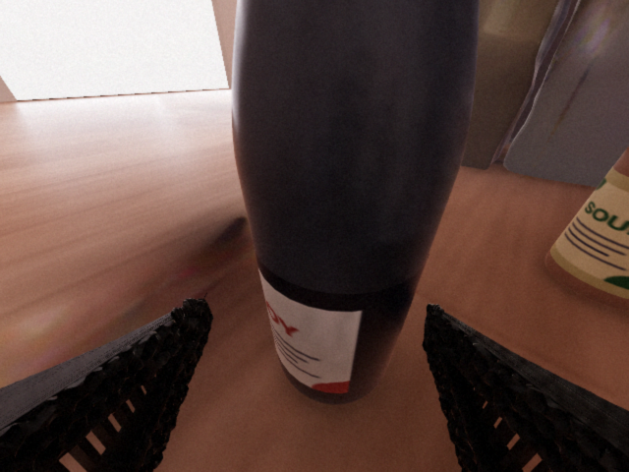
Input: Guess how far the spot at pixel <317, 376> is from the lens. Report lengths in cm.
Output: 9.0 centimetres
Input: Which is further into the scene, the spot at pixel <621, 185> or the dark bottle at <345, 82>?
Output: the spot at pixel <621, 185>
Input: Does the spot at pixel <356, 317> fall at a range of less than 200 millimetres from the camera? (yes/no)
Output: yes
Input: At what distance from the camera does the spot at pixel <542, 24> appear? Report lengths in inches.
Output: 10.5 inches
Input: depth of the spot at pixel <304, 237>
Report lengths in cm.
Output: 5.1 centimetres
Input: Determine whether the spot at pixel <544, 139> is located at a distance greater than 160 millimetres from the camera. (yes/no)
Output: yes
